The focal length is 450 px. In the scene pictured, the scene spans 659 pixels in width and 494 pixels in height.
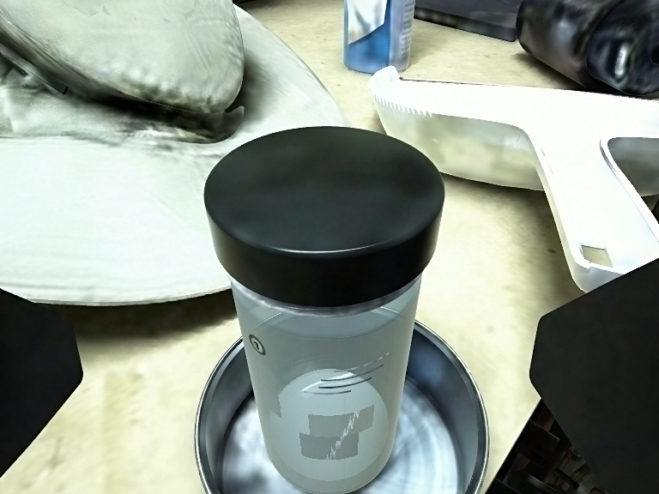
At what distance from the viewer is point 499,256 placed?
23.9 cm

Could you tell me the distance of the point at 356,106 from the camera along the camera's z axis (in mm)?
391

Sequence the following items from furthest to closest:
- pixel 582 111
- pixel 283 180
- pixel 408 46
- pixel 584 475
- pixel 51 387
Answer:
pixel 584 475, pixel 408 46, pixel 582 111, pixel 283 180, pixel 51 387

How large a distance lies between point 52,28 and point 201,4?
0.092m

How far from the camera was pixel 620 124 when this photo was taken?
35.2 cm

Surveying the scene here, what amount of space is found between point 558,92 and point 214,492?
0.395 meters

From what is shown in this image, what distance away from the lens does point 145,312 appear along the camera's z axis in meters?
0.209

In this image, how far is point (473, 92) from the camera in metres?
0.391

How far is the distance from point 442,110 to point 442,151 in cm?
12.3

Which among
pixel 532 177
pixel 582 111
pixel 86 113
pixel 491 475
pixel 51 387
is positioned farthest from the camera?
pixel 582 111

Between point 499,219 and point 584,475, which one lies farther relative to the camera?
point 584,475

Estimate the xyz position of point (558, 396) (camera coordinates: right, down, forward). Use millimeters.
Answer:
(33, 21, 65)

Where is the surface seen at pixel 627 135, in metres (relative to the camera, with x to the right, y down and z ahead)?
(0.150, -0.056, 0.227)

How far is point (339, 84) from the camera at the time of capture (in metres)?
0.431

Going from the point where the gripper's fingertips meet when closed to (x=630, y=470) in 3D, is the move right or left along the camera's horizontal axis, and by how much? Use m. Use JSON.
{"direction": "right", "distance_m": 0.037}

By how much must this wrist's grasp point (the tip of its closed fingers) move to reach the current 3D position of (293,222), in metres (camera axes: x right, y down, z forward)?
(-0.003, -0.020, 0.010)

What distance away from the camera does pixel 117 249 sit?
18.6 cm

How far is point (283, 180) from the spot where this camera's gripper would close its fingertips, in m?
0.036

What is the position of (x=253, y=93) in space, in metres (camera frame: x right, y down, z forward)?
(-0.052, -0.105, 0.309)

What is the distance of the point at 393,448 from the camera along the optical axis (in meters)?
0.158

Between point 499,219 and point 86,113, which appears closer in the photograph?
point 86,113

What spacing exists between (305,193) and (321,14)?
25.08 inches

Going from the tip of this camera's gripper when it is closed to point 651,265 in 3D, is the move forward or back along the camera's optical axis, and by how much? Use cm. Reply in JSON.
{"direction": "back", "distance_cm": 2.6}

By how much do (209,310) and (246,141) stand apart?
0.397 feet

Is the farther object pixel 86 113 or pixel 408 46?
pixel 408 46

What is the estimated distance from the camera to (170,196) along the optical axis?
0.699 feet
